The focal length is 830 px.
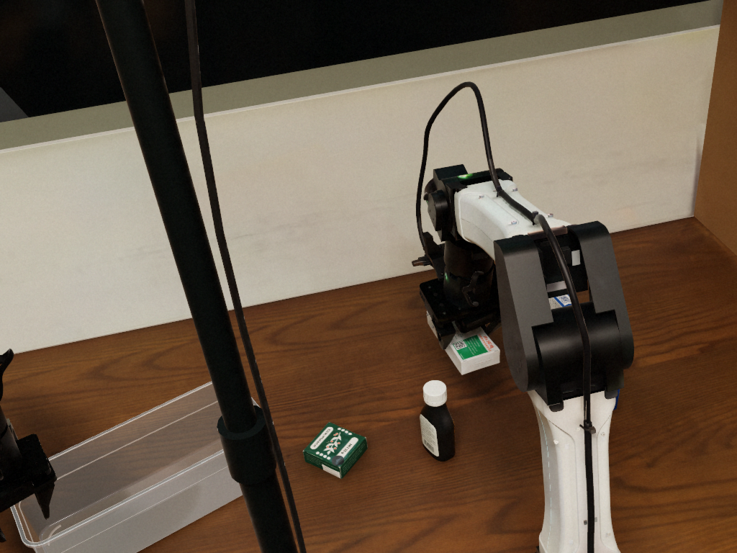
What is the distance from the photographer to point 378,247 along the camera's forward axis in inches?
56.36

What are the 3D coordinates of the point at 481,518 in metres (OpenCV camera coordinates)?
(0.140, 0.301, 1.024)

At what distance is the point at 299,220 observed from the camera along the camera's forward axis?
4.500ft

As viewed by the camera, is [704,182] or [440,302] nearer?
[440,302]

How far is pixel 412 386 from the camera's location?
1.233 meters

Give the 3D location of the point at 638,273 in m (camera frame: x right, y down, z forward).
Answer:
(0.461, -0.006, 1.409)

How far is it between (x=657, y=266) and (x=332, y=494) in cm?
71.0

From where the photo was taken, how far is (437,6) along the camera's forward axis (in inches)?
50.23

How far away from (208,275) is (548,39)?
1.054 meters

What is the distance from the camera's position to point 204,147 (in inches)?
15.22

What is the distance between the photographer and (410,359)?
4.208 feet

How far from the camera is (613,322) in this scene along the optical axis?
66.1 cm

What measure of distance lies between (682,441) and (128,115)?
0.928 meters

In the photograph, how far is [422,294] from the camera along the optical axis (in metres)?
1.014

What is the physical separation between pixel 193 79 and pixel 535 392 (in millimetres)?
434

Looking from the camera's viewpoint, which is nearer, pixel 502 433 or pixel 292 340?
pixel 502 433

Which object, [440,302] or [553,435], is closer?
[553,435]
